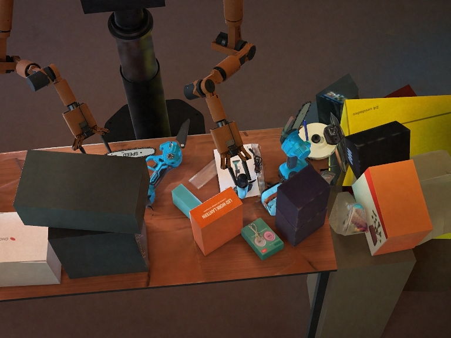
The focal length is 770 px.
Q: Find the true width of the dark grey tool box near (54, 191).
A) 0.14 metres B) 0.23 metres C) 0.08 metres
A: B
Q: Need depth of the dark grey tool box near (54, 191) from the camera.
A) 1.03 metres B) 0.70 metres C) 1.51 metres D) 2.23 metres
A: D
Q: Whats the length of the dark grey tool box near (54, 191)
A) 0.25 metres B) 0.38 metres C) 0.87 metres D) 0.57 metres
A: B
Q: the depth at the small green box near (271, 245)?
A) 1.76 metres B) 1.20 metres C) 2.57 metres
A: C
